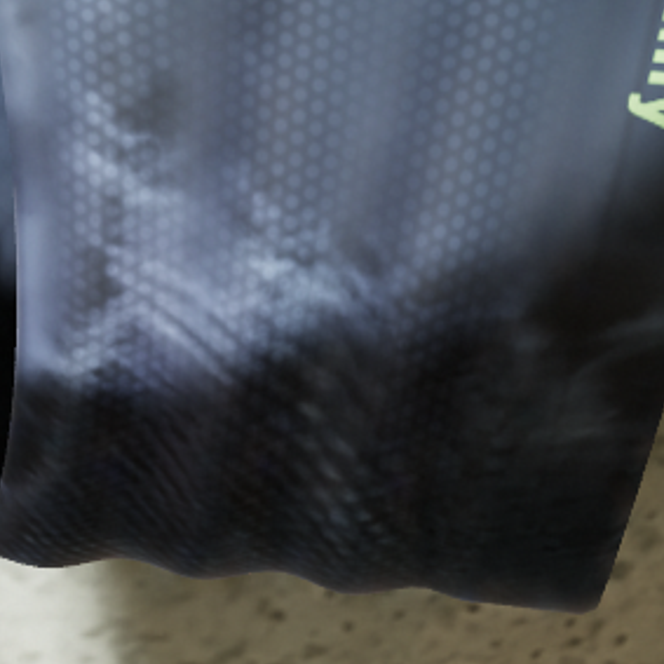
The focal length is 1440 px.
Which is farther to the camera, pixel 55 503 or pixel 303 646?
pixel 303 646

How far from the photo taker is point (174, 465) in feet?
0.503

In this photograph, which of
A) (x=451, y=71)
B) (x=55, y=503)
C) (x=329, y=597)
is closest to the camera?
(x=451, y=71)

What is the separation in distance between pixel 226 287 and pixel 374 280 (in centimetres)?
1.4

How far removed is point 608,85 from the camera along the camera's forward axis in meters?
0.134

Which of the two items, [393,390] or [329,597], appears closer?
[393,390]

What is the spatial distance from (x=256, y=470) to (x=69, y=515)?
23 mm

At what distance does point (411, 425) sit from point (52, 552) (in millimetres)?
49

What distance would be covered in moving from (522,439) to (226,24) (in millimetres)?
49

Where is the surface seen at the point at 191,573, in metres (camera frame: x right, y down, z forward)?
(-0.017, 0.028, 0.168)

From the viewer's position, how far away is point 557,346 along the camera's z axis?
139 mm

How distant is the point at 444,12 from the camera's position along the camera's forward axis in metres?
0.135

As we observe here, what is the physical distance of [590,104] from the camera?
0.135 metres

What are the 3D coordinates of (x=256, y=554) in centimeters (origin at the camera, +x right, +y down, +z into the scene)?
(-0.9, 2.6, 16.4)

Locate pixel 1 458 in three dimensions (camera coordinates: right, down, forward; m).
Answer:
(-0.044, 0.017, 0.192)

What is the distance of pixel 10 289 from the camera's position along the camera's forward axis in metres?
0.185

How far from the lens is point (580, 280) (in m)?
0.137

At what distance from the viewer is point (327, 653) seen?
0.815 ft

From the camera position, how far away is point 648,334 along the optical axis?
13.8cm

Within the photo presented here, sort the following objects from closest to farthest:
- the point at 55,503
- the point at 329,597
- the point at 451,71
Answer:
the point at 451,71
the point at 55,503
the point at 329,597

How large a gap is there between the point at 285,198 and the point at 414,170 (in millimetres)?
12
